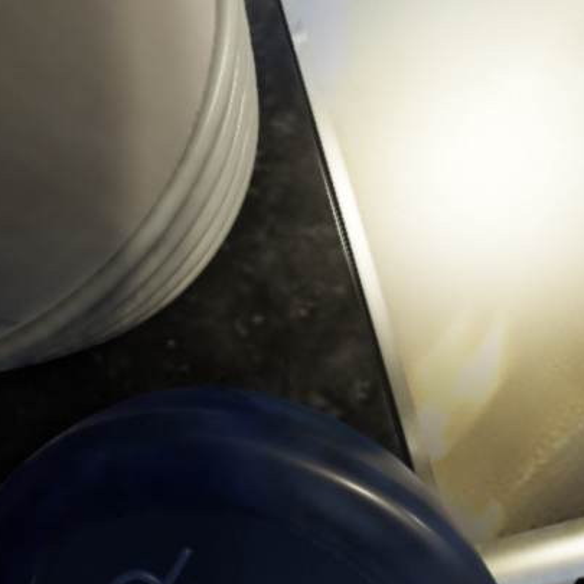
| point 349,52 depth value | 246 mm |
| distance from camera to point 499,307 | 244 mm |
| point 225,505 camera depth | 67 mm |
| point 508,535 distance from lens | 239 mm |
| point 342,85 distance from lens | 246 mm |
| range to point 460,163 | 246 mm |
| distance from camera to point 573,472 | 241 mm |
